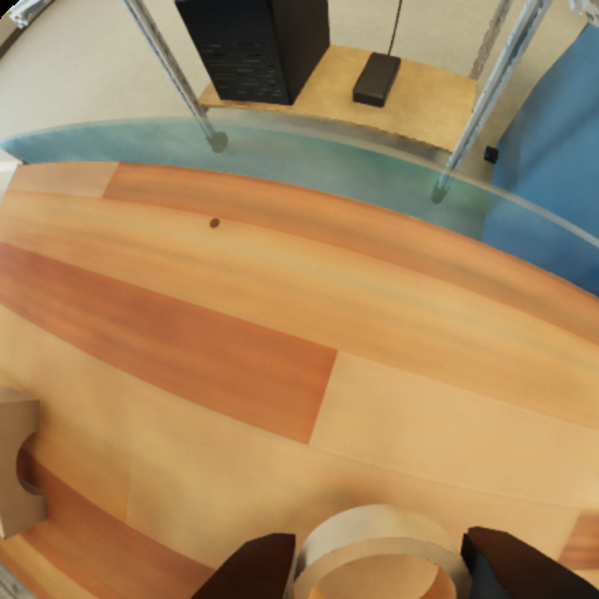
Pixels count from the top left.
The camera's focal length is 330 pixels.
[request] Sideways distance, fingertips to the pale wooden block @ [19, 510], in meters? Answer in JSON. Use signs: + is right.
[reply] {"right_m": -0.15}
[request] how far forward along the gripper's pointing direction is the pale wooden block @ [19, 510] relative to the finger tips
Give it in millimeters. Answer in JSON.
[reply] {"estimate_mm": 10}
